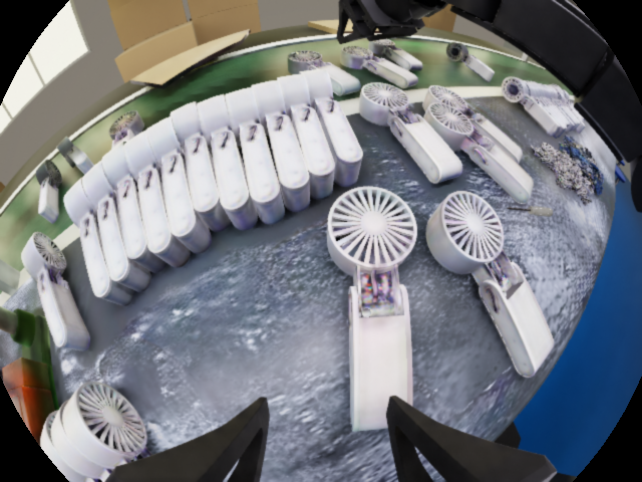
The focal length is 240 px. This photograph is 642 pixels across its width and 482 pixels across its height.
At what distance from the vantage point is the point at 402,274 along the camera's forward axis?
187mm

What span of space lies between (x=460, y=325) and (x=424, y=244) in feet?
0.26

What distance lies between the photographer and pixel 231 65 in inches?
17.47

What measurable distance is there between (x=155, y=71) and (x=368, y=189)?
0.65 meters

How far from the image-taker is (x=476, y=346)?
0.15m

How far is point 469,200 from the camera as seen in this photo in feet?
0.61

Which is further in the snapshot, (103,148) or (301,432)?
(103,148)

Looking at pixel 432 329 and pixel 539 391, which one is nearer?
pixel 432 329

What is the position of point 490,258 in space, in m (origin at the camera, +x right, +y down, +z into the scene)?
(0.133, 0.014, 0.156)

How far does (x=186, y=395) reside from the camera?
0.451 feet

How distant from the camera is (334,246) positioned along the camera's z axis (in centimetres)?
16.3

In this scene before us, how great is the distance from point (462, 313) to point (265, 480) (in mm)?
202

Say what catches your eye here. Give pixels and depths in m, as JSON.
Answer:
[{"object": "white fan", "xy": [369, 229], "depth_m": 0.165}]

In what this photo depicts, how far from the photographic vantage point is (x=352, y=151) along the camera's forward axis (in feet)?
0.67

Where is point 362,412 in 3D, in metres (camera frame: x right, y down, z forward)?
(0.025, 0.102, 0.117)

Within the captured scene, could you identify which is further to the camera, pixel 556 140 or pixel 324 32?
pixel 324 32

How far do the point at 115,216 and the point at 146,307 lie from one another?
3.57 inches

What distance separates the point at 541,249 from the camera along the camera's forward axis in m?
0.20
